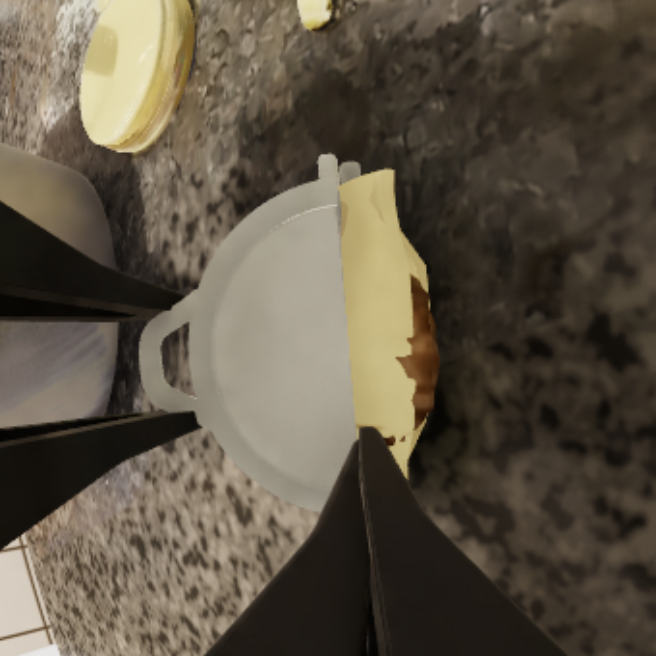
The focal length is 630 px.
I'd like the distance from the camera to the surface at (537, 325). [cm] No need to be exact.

13

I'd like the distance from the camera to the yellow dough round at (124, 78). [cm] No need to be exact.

23

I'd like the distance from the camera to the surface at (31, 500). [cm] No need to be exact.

10

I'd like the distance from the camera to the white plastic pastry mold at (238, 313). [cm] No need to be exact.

14

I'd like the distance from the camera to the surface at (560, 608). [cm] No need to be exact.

13

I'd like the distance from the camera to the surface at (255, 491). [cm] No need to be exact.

21

